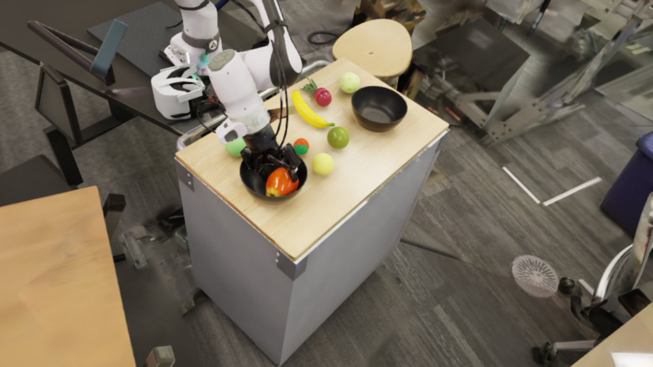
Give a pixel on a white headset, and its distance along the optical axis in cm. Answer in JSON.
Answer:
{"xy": [170, 83], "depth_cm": 153.5}

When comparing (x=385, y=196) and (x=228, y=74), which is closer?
(x=228, y=74)

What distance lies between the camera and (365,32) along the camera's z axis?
1993mm

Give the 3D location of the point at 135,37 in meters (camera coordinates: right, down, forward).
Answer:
(-0.713, -0.544, 1.783)

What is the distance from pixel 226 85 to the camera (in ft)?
3.356

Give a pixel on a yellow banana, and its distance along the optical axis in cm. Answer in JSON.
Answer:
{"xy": [303, 109], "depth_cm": 141.4}

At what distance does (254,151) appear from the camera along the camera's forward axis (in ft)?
3.710

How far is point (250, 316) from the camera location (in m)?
1.587

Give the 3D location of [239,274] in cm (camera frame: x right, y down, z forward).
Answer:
(-26.3, 27.7, 144.5)

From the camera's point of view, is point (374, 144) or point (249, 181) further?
point (374, 144)

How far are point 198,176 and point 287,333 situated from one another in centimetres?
57.2

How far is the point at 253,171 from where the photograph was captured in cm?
125.7

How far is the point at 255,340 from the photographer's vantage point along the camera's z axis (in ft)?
5.556

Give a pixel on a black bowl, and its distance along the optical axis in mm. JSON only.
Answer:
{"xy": [379, 102], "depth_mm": 1507}

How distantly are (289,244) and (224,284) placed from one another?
1.782 ft

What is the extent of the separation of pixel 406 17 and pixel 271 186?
1.445 m

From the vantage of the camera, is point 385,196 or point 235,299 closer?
point 385,196

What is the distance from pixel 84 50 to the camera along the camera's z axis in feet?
5.178

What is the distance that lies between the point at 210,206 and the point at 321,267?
0.350 m

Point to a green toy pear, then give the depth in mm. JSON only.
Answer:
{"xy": [335, 134], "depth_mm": 1330}

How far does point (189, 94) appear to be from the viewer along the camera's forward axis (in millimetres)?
1506
